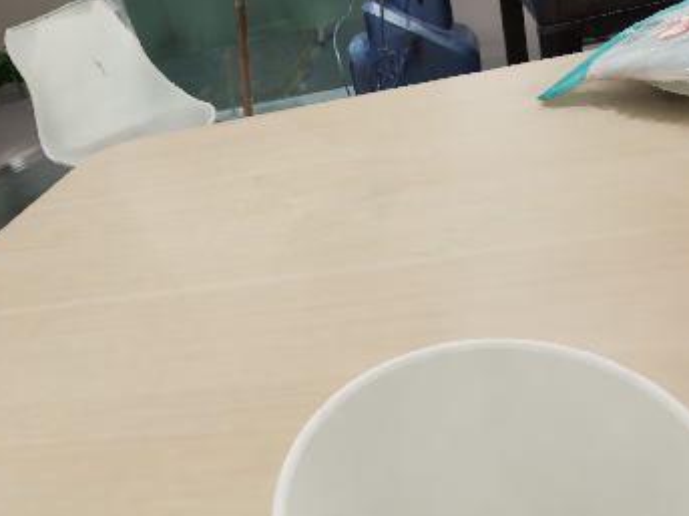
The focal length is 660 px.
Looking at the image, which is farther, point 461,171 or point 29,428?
point 461,171

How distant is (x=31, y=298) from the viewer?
1.446 ft

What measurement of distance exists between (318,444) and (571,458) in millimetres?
54

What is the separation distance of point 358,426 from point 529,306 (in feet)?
0.64

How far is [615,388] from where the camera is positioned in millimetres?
134

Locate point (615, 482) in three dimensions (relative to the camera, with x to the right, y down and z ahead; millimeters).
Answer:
(53, 44, 142)

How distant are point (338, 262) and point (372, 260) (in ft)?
0.07

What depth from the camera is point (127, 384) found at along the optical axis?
33.4cm

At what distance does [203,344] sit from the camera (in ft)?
1.15

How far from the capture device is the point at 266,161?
1.884ft

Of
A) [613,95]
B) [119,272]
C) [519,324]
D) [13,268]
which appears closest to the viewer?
[519,324]

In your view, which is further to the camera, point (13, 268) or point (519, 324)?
point (13, 268)

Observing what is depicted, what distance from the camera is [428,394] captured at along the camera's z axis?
5.97 inches

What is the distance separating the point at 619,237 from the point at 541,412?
0.23 m

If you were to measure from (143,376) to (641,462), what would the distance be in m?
0.26

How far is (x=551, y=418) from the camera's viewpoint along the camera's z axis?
0.15 meters

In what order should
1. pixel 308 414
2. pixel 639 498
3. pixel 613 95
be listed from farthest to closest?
pixel 613 95, pixel 308 414, pixel 639 498

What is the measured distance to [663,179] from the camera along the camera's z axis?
0.40m

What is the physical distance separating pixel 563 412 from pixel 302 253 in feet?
0.92

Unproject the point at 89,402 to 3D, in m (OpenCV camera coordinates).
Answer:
(-0.126, 0.070, 0.327)

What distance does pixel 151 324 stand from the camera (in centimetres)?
37.9

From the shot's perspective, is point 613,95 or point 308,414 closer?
point 308,414

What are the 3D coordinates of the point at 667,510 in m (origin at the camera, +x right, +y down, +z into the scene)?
(0.058, 0.045, 0.130)
